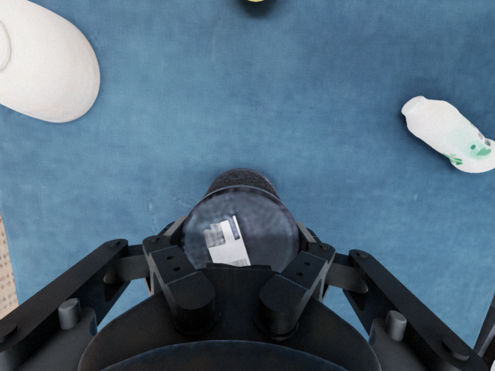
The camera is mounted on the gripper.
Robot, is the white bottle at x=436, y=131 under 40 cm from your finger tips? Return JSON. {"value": true}
